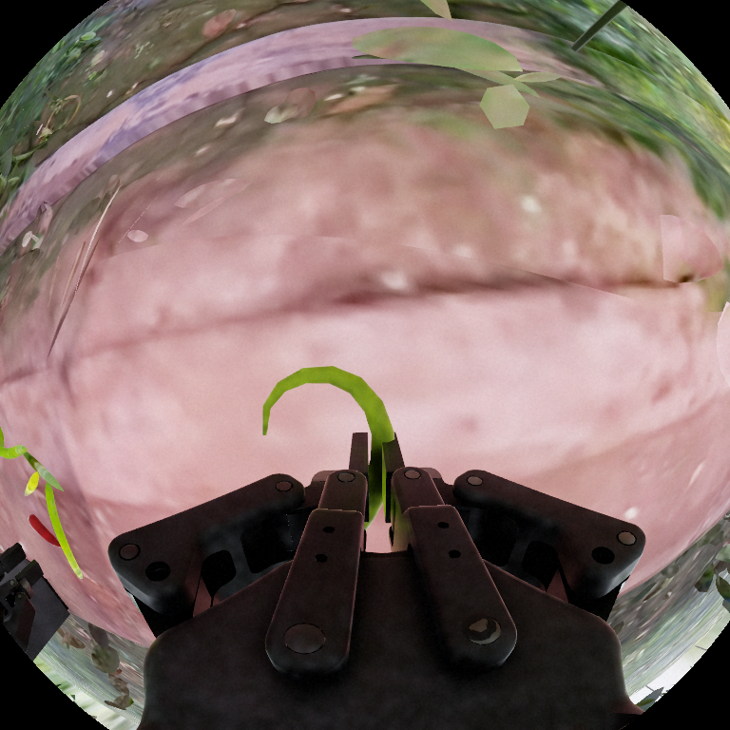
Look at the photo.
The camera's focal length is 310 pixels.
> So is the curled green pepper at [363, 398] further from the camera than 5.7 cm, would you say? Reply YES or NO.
YES.
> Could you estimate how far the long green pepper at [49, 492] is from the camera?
About 17.9 cm.
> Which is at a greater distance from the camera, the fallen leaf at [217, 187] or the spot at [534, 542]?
The fallen leaf at [217, 187].
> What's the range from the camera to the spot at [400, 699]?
About 2.4 cm.
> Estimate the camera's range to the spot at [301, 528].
About 7.9 cm.
